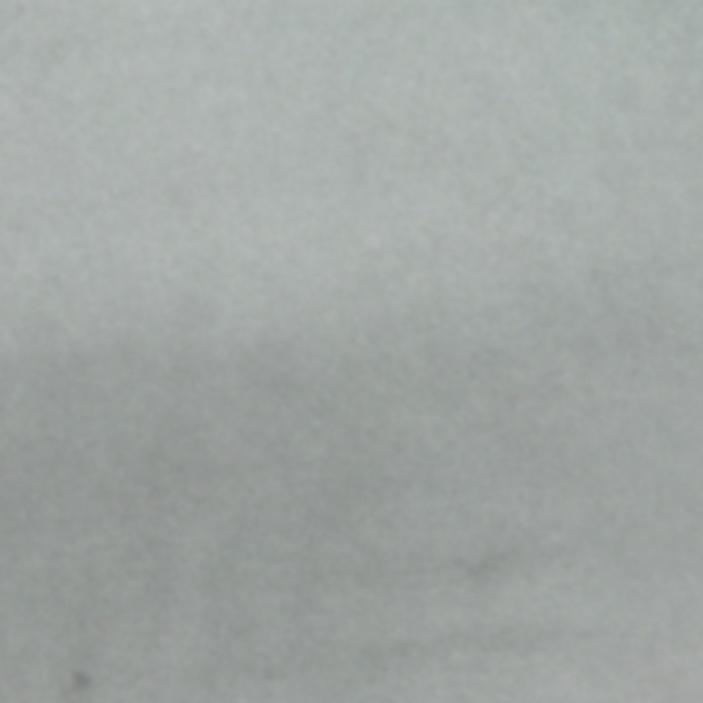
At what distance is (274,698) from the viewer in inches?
20.76

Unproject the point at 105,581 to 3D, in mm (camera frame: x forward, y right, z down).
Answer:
(526, -64, 59)

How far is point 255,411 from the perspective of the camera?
52.7 centimetres

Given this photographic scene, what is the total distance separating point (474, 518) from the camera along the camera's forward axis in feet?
1.735

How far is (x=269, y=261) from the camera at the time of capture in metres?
0.528

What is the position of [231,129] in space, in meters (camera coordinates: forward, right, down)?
(0.527, -0.031, -0.058)

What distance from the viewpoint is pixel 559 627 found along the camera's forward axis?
20.84 inches

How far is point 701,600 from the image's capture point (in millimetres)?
530

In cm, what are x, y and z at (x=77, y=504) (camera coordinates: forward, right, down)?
(52.6, -7.1, 4.0)

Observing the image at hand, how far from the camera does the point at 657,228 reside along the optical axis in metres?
0.530

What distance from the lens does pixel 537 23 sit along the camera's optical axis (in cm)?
52.9

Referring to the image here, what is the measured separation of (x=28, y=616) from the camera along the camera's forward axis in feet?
1.725
